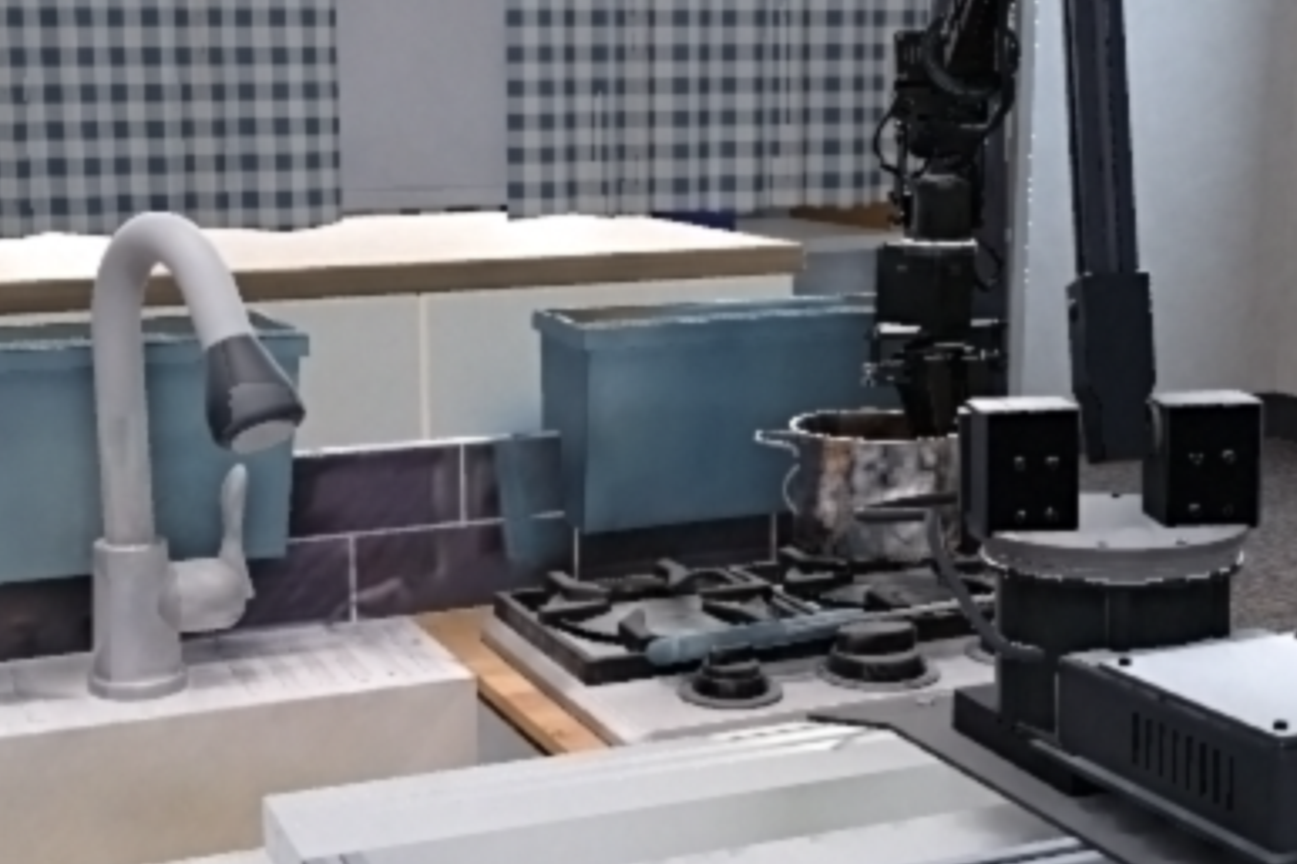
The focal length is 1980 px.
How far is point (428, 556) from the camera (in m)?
1.091
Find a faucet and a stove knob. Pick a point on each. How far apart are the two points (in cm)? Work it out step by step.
Faucet: pixel (236, 378), depth ≈ 83.8 cm
Stove knob: pixel (714, 677), depth ≈ 90.7 cm
Offset across the image ≈ 24.7 cm
Depth offset = 90.7 - 83.8 = 6.9 cm
Distance = √(offset across the image² + depth offset²) = √(24.7² + 6.9²) = 25.6 cm
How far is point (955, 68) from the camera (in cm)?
95.9
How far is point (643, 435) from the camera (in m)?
1.082
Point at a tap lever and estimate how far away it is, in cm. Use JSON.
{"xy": [199, 593], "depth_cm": 96.2}
